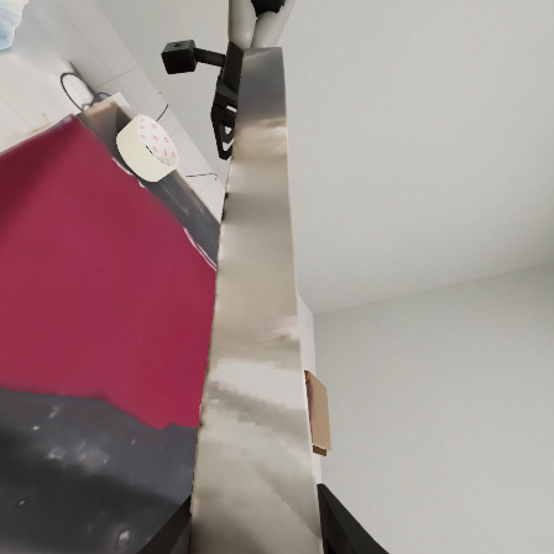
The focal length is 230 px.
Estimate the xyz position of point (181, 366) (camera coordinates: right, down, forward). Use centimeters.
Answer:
(-16.1, 14.8, 35.3)

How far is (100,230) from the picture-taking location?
12.08 inches

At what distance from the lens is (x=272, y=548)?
2.34 inches

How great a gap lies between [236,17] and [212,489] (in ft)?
1.527

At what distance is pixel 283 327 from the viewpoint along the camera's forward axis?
0.101 m

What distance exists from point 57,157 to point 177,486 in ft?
1.511

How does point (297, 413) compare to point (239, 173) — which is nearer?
point (297, 413)

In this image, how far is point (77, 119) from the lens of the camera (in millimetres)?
330

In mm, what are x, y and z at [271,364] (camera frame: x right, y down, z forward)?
(-4, 36, 91)

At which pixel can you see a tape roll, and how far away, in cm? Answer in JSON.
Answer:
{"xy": [156, 139], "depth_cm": 43.5}

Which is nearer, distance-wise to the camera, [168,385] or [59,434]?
[59,434]

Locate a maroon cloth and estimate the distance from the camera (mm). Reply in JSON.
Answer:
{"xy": [29, 294], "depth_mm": 215}

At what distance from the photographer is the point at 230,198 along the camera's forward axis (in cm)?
13.8

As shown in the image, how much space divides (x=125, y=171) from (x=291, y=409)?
1.462 feet

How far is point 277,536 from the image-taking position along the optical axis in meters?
0.061

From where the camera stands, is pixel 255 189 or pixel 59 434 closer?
pixel 255 189

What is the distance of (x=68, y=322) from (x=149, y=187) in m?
0.272

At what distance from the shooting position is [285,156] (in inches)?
6.66

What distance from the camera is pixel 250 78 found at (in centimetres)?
22.8
